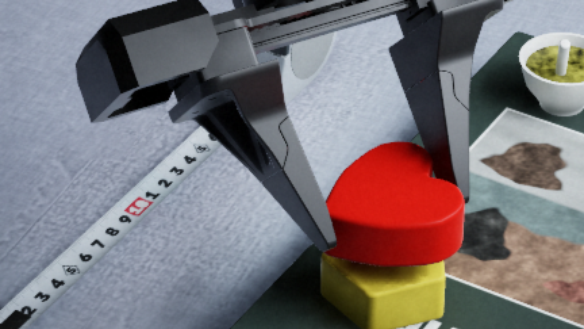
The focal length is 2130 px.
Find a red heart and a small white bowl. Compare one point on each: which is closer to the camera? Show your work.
Red heart: at (408, 210), depth ~ 79.4 cm
Small white bowl: at (560, 56), depth ~ 91.4 cm
Compare the depths: 79.4 < 91.4
Answer: red heart
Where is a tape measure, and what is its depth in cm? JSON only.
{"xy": [58, 270], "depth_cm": 88.8}
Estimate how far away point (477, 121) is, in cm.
93.0
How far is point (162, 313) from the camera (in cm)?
87.5
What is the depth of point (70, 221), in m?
0.92
